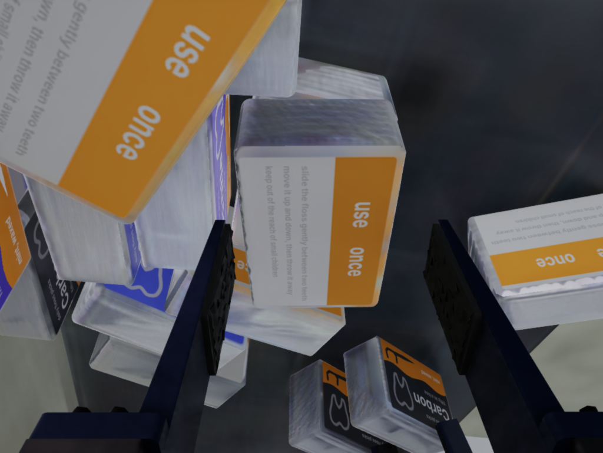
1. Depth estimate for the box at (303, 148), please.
15.2 centimetres
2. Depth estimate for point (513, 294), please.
22.3 centimetres
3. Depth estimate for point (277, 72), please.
14.6 centimetres
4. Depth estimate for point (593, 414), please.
9.7 centimetres
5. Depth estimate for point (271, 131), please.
15.8 centimetres
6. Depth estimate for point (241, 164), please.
15.6 centimetres
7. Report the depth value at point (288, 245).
18.2 centimetres
